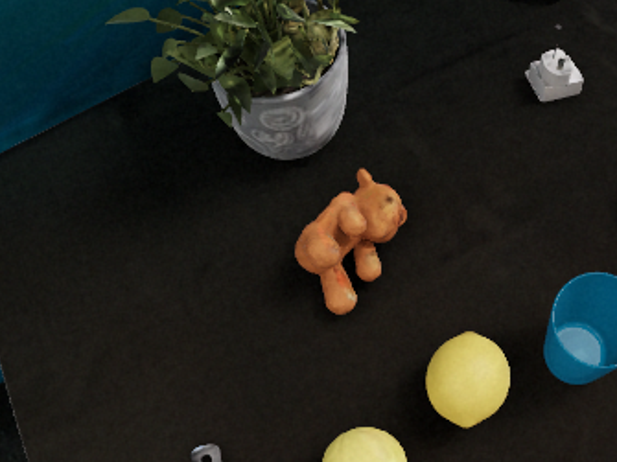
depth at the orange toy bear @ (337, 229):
600mm
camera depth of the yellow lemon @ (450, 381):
513mm
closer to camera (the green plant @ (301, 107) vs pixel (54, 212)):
The green plant @ (301, 107)
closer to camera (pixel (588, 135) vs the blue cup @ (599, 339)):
The blue cup @ (599, 339)
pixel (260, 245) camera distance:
655mm
